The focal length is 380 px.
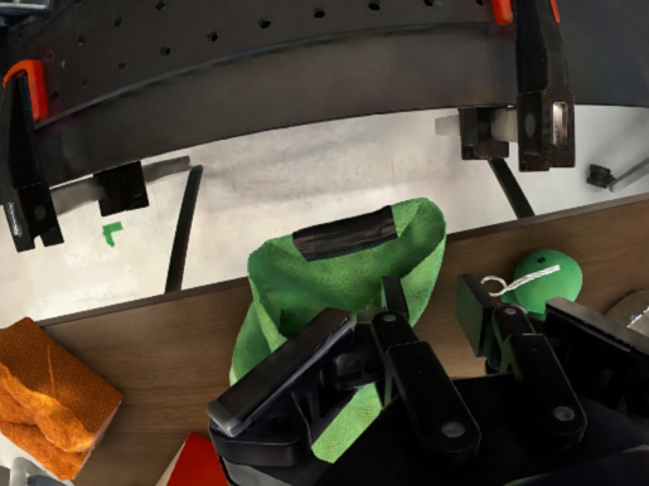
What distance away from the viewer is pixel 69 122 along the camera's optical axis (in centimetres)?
18.5

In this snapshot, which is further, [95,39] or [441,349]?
[441,349]

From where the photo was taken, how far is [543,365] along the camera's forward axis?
0.268 ft

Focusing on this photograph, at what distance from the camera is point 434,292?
207 mm

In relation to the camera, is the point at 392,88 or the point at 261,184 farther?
the point at 261,184

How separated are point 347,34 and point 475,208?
2.695ft

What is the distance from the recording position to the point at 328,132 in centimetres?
87.1

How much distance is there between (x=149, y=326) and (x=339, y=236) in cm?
14.0

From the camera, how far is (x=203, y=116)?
0.181 meters

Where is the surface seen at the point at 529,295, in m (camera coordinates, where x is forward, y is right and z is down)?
(0.178, 0.107, 0.027)

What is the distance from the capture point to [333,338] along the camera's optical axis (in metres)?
0.111

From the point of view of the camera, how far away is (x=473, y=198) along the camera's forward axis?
0.890 meters

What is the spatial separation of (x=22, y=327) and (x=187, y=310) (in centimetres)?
14.4

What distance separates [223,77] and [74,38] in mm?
94

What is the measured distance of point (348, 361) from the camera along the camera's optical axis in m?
0.116

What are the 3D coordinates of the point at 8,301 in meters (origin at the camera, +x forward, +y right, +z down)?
(1.091, -1.196, 0.203)

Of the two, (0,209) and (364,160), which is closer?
(364,160)
